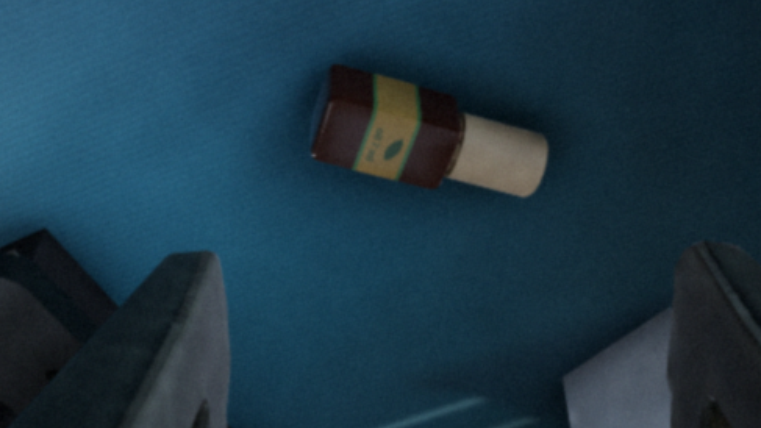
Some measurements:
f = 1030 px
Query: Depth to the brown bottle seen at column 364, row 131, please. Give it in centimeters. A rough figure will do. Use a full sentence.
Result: The range from the camera to the brown bottle seen at column 364, row 131 is 25 centimeters.
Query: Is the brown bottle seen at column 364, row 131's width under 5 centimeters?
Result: yes
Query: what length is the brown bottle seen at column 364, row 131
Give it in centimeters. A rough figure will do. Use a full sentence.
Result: The span of the brown bottle seen at column 364, row 131 along its longest direction is 4 centimeters.
